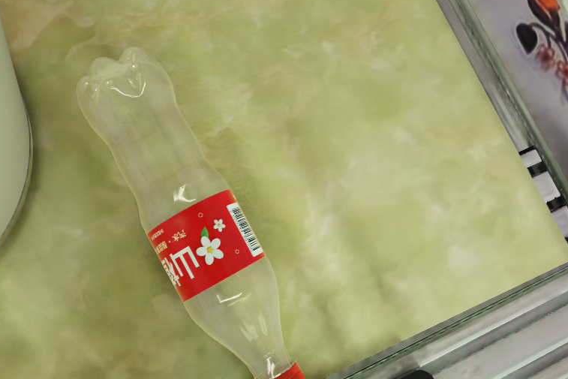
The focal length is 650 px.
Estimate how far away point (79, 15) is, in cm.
47.0
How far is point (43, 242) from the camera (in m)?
0.422
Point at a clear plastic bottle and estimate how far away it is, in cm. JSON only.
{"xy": [152, 166], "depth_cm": 39.2}
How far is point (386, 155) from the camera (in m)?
0.475
